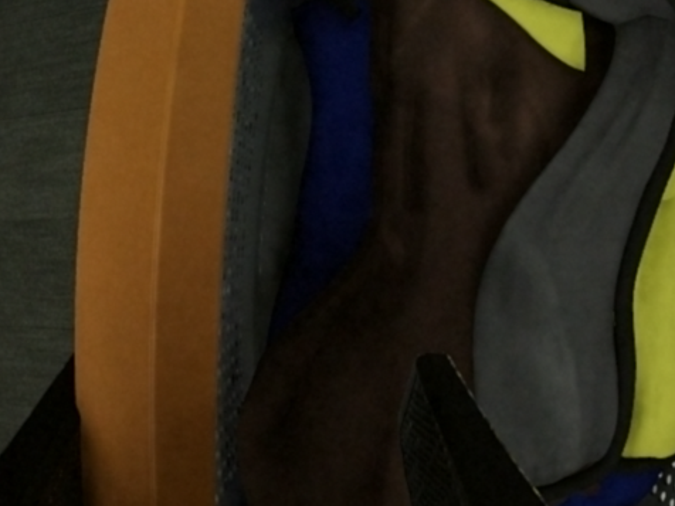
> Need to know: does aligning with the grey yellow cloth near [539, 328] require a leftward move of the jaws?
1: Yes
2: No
2
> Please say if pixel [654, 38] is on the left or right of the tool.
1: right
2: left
1
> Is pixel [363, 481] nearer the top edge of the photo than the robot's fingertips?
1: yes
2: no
2
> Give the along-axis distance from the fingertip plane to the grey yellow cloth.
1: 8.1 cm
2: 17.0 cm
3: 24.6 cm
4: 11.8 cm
1
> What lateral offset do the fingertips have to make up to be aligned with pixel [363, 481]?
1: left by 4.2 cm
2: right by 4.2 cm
2
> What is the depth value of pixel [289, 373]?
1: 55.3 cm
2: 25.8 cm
2
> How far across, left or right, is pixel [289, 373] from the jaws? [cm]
Right by 0.8 cm.
